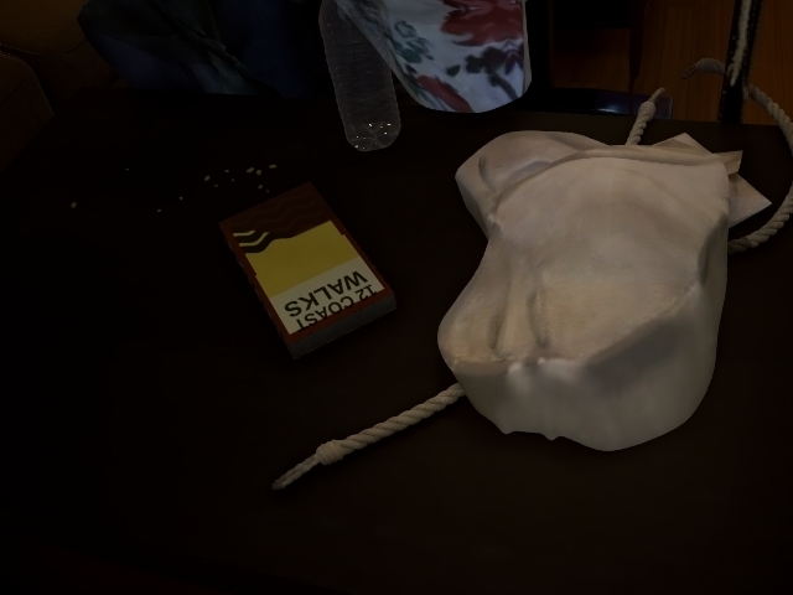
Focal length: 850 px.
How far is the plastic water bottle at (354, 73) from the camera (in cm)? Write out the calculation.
Real size ≈ 5.9 cm
Edges: (332, 78), (390, 66)
Apparent size = √((390 − 332)² + (78 − 66)²) = 59 px
Depth = focal length × real size / apparent size = 850 × 5.9 / 59 = 85.0 cm
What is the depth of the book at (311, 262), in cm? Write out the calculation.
Real size ≈ 10.3 cm
Edges: (257, 294), (354, 239)
Apparent size = √((354 − 257)² + (294 − 239)²) = 112 px
Depth = focal length × real size / apparent size = 850 × 10.3 / 112 = 78.2 cm
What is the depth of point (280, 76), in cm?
110.8
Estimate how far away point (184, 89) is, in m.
1.06
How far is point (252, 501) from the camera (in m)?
0.63
